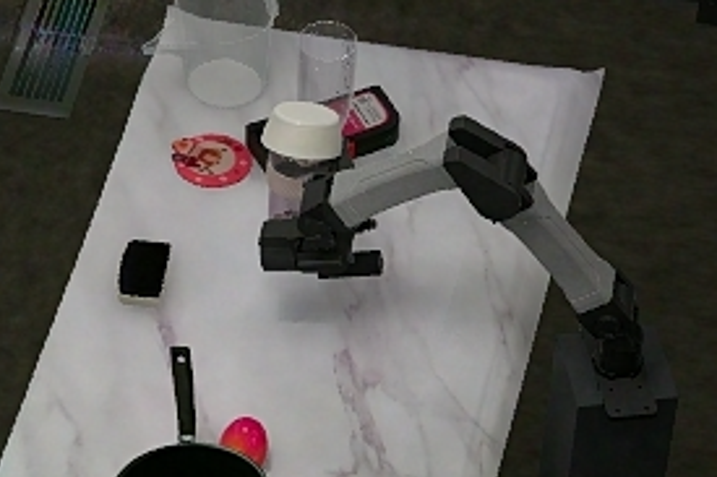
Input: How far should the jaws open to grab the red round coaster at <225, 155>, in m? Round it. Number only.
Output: 0.1
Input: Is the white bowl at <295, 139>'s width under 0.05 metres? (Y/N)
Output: N.
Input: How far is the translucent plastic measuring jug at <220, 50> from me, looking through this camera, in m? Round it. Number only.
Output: 5.1
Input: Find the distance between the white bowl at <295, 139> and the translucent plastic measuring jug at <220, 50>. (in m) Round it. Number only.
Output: 0.3
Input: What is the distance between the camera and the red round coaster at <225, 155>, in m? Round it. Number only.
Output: 5.1
